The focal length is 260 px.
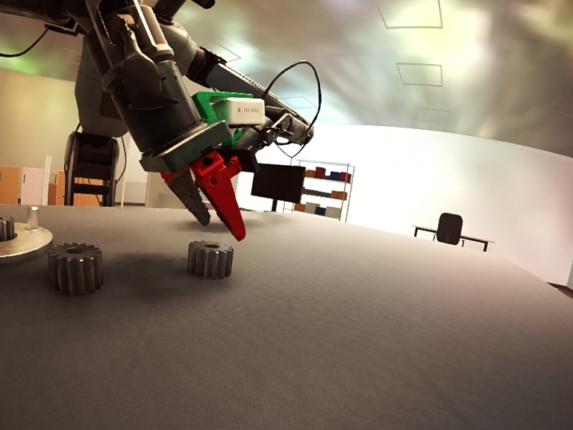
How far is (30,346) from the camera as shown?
64 mm

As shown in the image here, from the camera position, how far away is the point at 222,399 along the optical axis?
83 millimetres

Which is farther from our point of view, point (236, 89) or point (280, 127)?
point (236, 89)

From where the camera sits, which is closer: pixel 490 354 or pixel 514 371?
pixel 514 371

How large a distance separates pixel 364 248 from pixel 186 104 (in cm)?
42.3

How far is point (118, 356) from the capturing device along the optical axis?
88 mm

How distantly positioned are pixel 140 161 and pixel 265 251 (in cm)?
20.5

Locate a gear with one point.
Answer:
(220, 255)

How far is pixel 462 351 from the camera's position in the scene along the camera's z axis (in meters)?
0.129

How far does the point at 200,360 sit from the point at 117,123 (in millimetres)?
767

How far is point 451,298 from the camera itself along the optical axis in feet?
0.777

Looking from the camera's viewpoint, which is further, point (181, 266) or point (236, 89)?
point (236, 89)

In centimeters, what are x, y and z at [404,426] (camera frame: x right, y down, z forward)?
(4.9, 8.7, 7.2)

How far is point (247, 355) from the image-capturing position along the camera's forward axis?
0.117 metres

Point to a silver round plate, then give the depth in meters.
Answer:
(25, 243), 0.148 meters

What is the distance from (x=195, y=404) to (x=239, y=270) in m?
0.176

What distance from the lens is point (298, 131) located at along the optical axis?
63.1cm

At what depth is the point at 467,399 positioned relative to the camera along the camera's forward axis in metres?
0.082

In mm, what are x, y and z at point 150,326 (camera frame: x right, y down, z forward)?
(-77, 63, 121)
